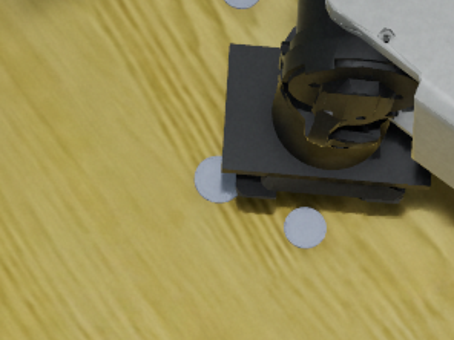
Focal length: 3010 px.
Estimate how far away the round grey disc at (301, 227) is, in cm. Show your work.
Physical size: about 2.2 cm
Edges: (284, 227), (326, 227)
Apparent size = 326 - 284 = 42 px
Distance = focal length * physical size / apparent size = 3010 * 2.2 / 42 = 157.7 cm
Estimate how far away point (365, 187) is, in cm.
147.9
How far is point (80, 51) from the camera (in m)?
1.572
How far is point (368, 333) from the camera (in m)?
1.549
